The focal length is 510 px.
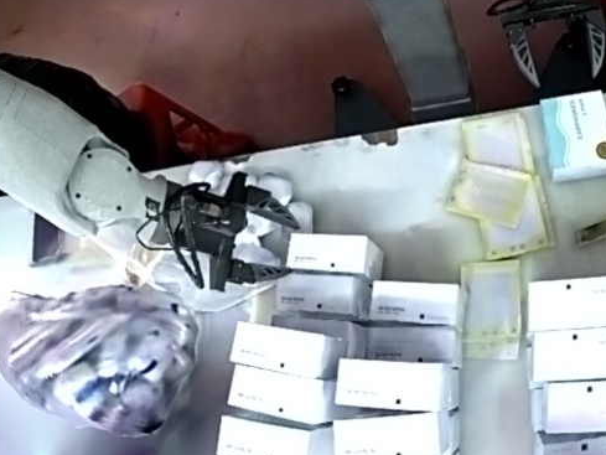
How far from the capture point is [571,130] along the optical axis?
0.59m

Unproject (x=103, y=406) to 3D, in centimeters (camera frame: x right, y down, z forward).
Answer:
(-29.0, 27.5, 69.6)

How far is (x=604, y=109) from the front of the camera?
0.58 m

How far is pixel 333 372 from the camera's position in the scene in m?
0.55

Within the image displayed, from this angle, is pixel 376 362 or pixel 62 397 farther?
pixel 62 397

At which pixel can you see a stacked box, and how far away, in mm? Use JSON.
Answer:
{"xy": [565, 301], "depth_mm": 430}

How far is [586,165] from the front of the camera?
57.6 cm

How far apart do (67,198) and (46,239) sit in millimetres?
550

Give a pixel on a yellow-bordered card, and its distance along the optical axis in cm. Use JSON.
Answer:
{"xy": [505, 140], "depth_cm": 66.8}

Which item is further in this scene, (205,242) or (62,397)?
(62,397)

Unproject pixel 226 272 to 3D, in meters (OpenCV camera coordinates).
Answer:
(-0.090, 0.053, 0.597)

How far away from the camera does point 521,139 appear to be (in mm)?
661

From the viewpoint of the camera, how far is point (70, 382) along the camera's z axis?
719mm

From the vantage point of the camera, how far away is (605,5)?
0.95 m

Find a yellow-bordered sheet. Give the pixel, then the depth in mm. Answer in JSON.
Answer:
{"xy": [485, 319], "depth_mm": 616}

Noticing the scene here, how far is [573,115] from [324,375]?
447 millimetres

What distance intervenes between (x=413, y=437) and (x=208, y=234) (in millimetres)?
309

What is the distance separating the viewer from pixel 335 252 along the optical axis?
2.079 feet

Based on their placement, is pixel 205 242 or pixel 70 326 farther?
pixel 70 326

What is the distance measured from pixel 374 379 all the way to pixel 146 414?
38.8cm
